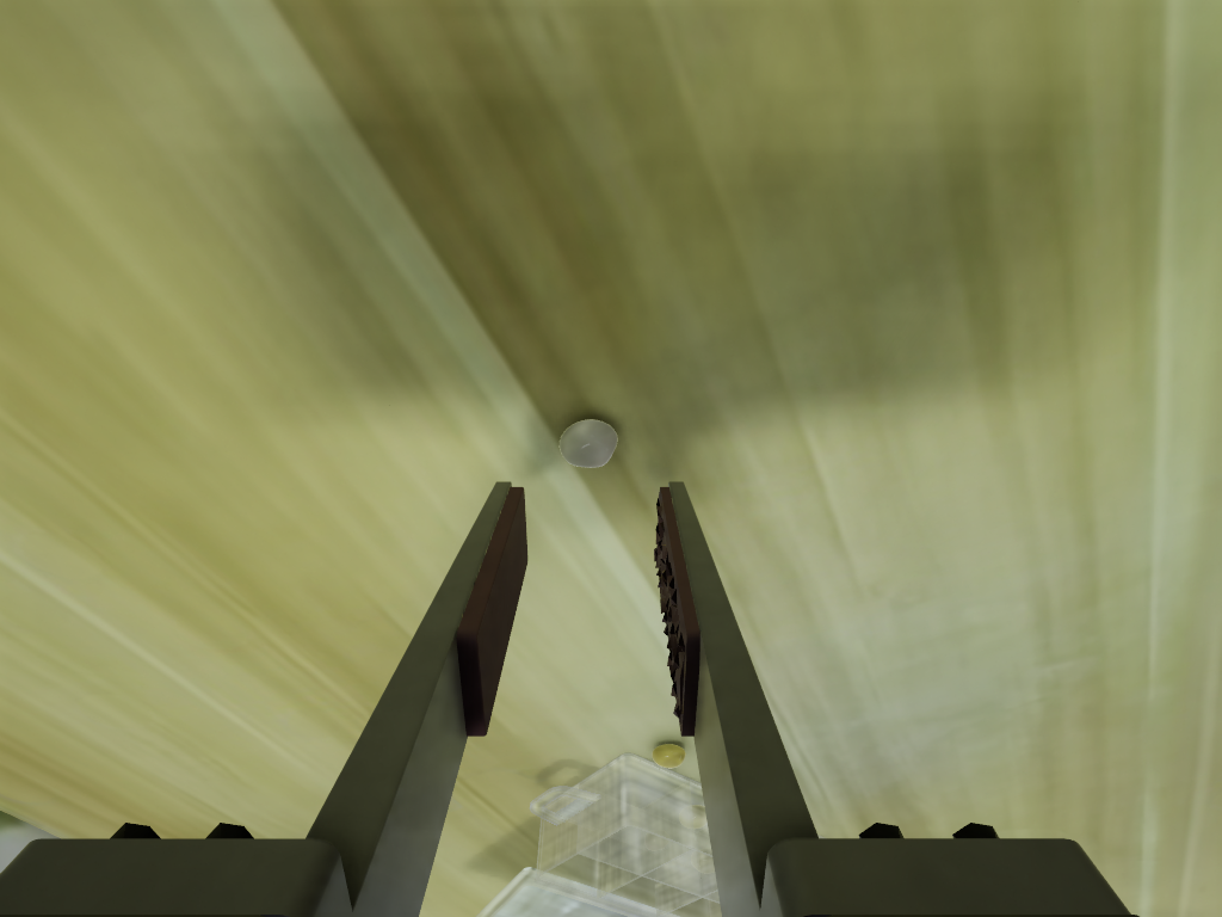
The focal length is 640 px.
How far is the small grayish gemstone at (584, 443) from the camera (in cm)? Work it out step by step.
Actual size ≈ 1.4 cm
Edges: (559, 443), (616, 443)
Size in the image = 616 - 559 = 57 px
Depth = focal length * actual size / size in the image = 640 * 1.4 / 57 = 15.7 cm
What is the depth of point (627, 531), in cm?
18.7
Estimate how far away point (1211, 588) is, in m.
0.200
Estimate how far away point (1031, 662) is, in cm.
22.2
